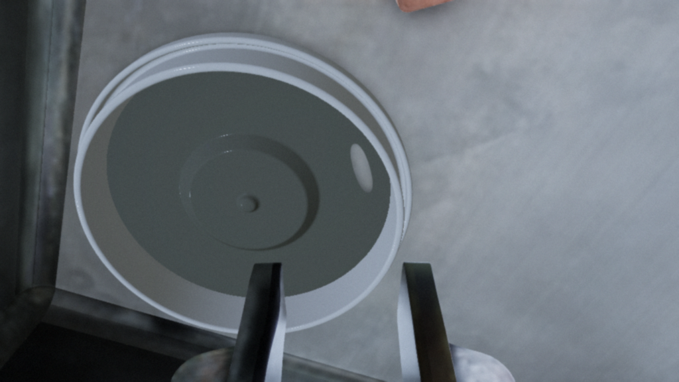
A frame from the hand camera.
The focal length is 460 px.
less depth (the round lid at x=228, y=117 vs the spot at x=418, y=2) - the spot at x=418, y=2
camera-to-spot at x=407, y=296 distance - 11 cm
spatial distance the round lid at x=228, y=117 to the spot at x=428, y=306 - 8 cm
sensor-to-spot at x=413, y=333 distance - 10 cm
